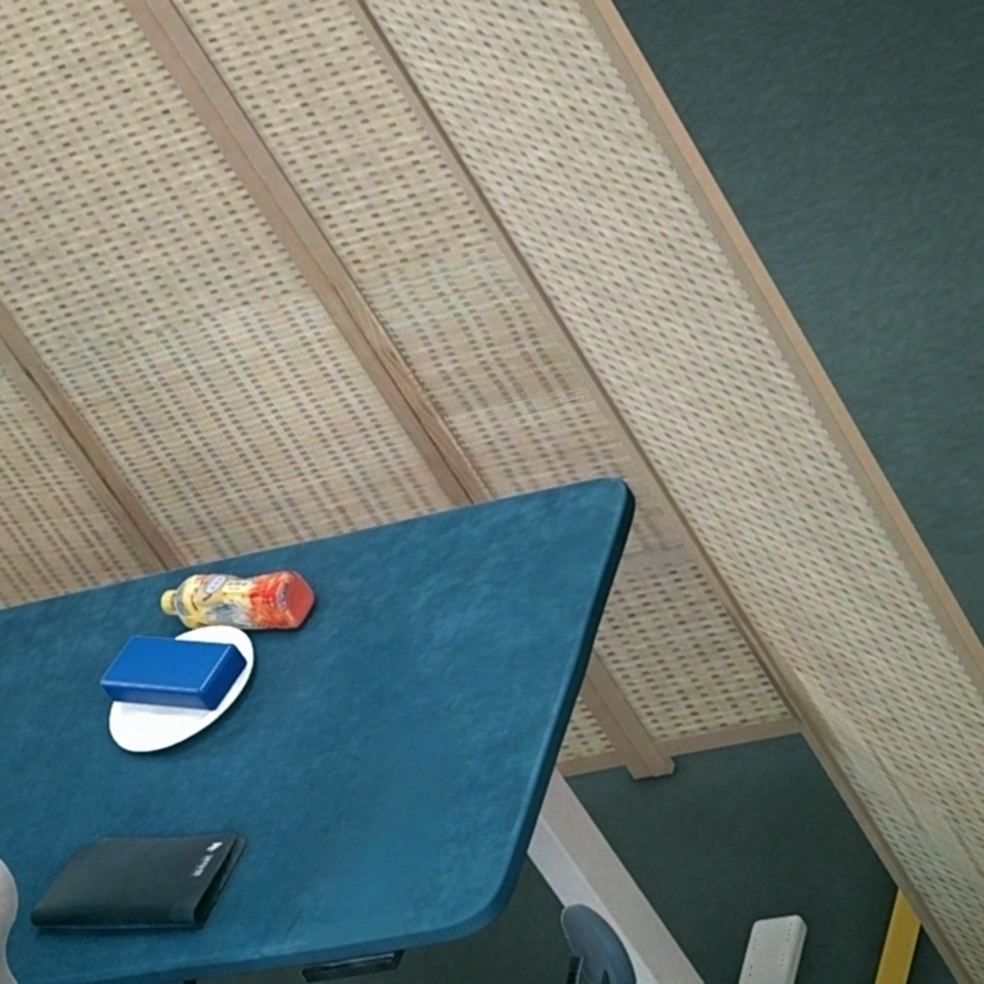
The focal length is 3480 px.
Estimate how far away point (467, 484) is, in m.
4.638
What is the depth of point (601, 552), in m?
4.056
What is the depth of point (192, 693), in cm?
417.2
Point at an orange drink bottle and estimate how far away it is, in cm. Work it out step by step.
Pixel: (260, 598)
Endpoints: (242, 579), (243, 628)
Span in the image = √((243 − 242)² + (628 − 579)²) = 49 px
Actual span ≈ 6.2 cm
Depth = focal length × actual span ÷ span in the image = 3480 × 6.2 ÷ 49 = 440.3 cm
